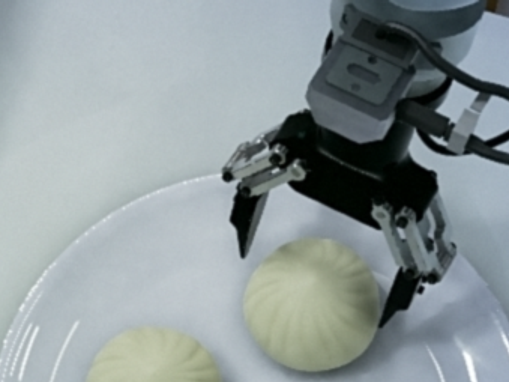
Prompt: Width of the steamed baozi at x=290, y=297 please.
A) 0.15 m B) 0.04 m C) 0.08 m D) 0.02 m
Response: C)

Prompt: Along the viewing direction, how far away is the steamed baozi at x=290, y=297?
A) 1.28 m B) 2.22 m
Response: A)

